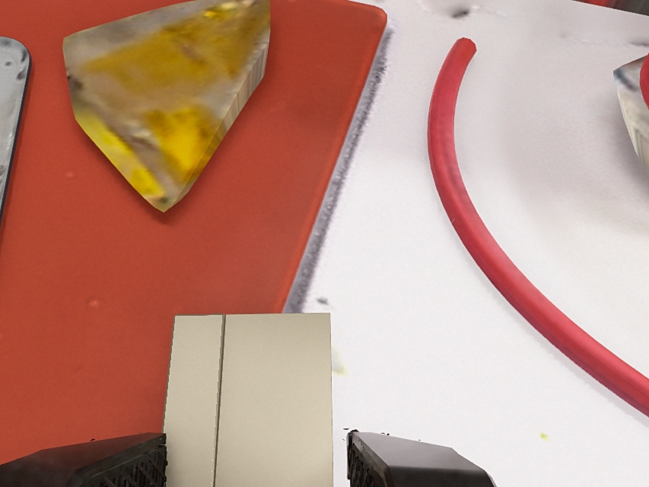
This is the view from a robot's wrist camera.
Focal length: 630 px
Query: How far do you reckon the surface at (270,276) is from the yellow packet near (180,86)?
(A) 3 cm
(B) 5 cm
(C) 8 cm
Result: B
Query: Roughly how much farther back than the surface at (185,354) is the surface at (270,276)?
(A) 4 cm
(B) 7 cm
Result: A
Query: Is it the case that the surface at (116,12) lies farther from the camera than the yellow packet near (180,86)?
(A) Yes
(B) No
Result: A
Query: Is distance camera to the surface at (509,295) smaller than 26 cm?
(A) Yes
(B) No
Result: A
Query: Give me the range from the camera to the surface at (128,267).
(A) 8 cm
(B) 12 cm
(C) 6 cm
Result: B
Query: distance camera the surface at (149,372)
(A) 22 cm
(B) 11 cm
Result: B
Query: What's the range from the camera to the surface at (22,286)?
(A) 11 cm
(B) 6 cm
Result: A
